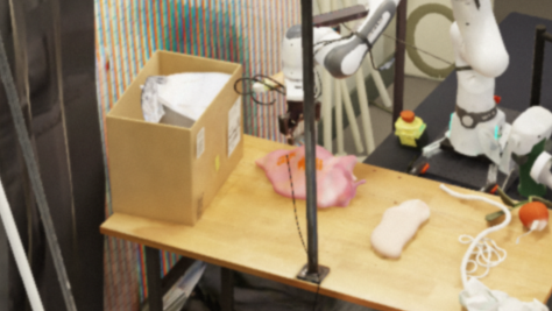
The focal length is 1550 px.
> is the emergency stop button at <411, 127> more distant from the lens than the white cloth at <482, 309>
yes
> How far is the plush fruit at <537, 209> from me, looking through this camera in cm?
419 centimeters
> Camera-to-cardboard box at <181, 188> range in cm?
421 centimeters
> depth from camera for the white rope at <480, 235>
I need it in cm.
412 centimeters
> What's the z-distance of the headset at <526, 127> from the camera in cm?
446 centimeters
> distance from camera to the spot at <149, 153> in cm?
419 centimeters
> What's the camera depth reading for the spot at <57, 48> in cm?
421 centimeters
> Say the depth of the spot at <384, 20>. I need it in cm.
421 centimeters
